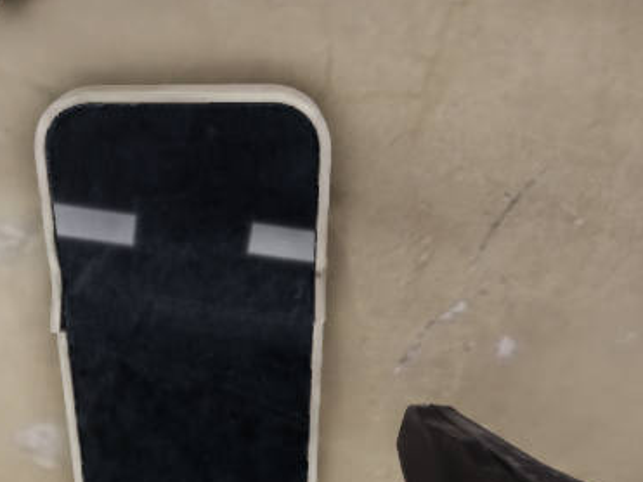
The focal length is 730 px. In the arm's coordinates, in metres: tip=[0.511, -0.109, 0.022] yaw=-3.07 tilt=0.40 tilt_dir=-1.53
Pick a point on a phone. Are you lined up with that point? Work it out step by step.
Phone: pixel (222, 174)
Where the gripper would land: (199, 270)
Gap right in the picture ≈ 0.007 m
Gap up in the picture ≈ 0.028 m
Picture right, in the arm's axes = (cos(yaw), sin(yaw)) = (cos(-3.07), sin(-3.07)) = (-0.997, -0.072)
Picture up, in the arm's axes = (-sin(yaw), cos(yaw)) = (0.072, -0.997)
Move = gap right * picture right + gap up * picture up = 0.007 * (-0.997, -0.072) + 0.028 * (0.072, -0.997) = (-0.005, -0.028) m
Goal = tip + move = (0.511, -0.109) + (-0.005, -0.028) = (0.506, -0.137) m
Distance to move = sqrt((-0.005)^2 + (-0.028)^2) = 0.028 m
Lined up (within 0.02 m)? 0.028 >= 0.02, so no
